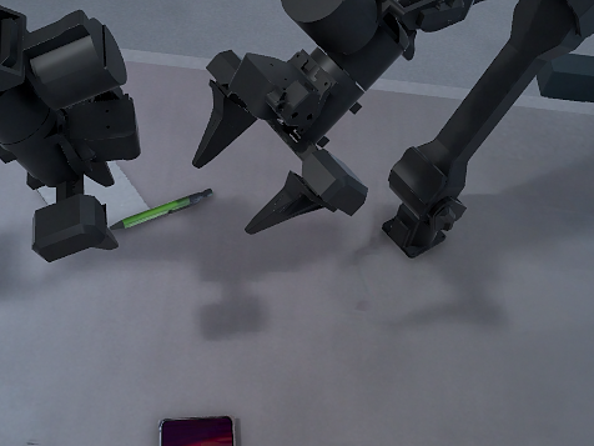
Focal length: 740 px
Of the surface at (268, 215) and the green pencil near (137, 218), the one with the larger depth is the green pencil near (137, 218).
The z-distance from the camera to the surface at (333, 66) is 611 mm.
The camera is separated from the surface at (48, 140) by 626 mm.
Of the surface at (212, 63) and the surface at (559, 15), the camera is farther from the surface at (559, 15).
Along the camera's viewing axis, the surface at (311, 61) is 619 mm out.
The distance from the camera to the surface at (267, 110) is 576 mm.
